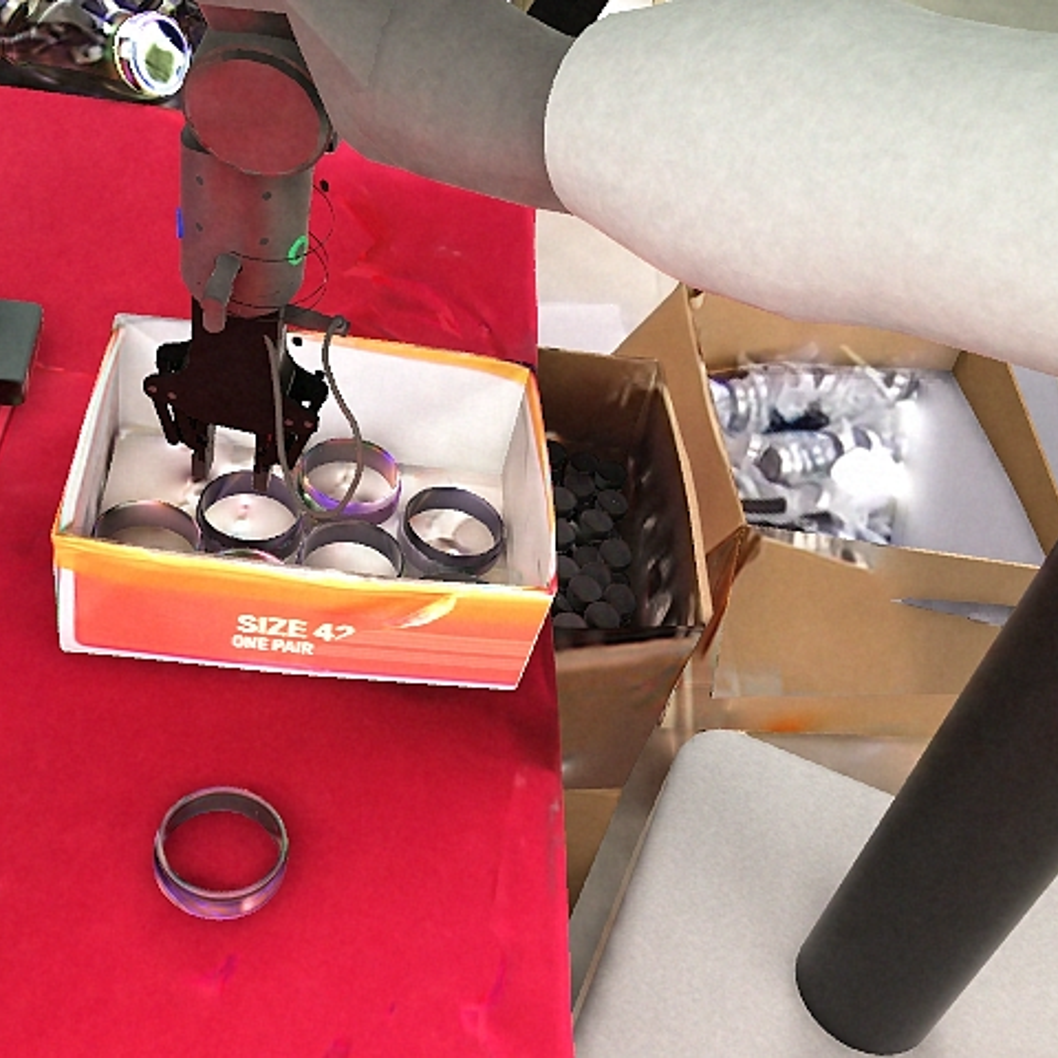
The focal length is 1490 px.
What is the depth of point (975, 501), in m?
1.86
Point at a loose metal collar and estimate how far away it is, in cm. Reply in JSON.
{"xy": [192, 895], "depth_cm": 79.6}
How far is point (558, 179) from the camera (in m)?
0.48
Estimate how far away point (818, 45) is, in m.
0.41
